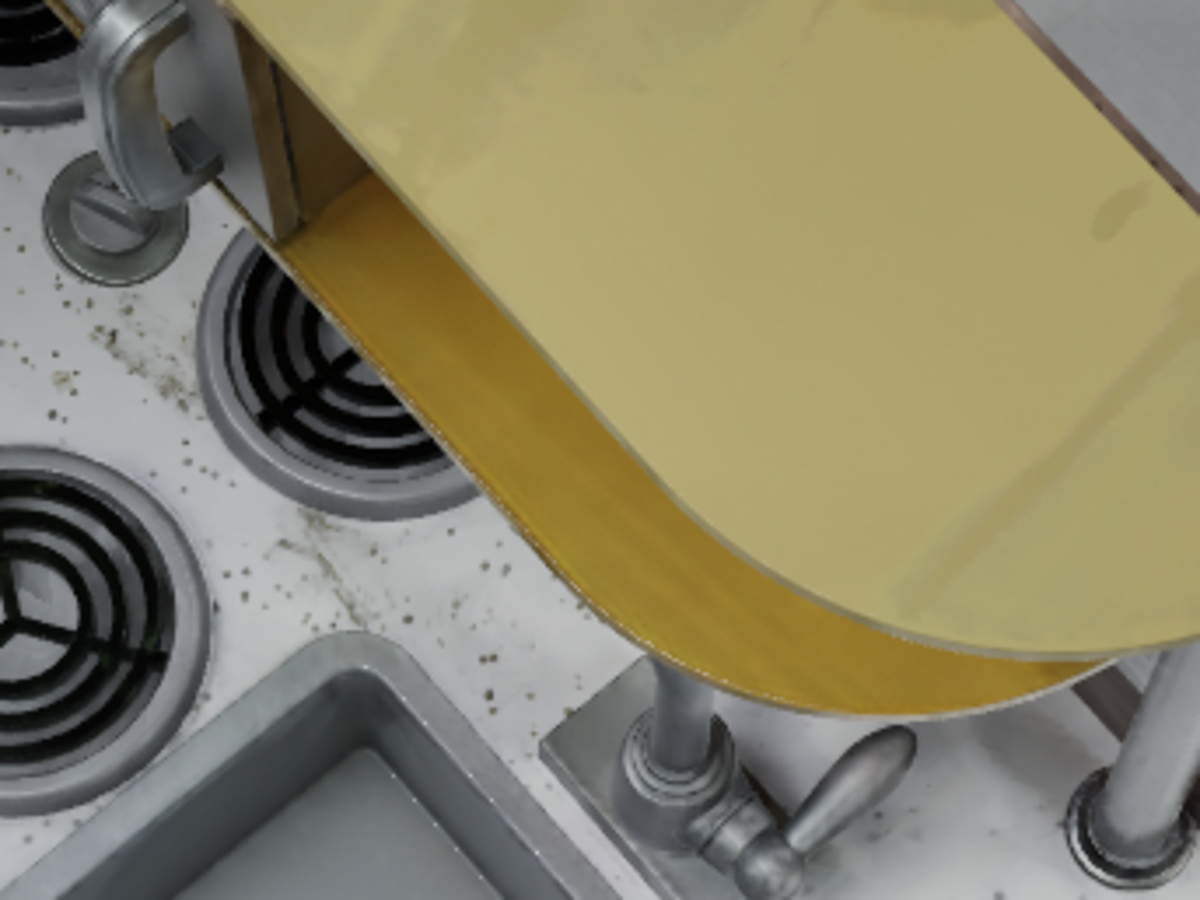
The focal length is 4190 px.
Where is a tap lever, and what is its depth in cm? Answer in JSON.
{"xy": [820, 817], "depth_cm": 141.2}
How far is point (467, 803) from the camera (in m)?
1.488
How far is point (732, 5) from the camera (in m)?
1.099
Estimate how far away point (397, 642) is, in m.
1.484
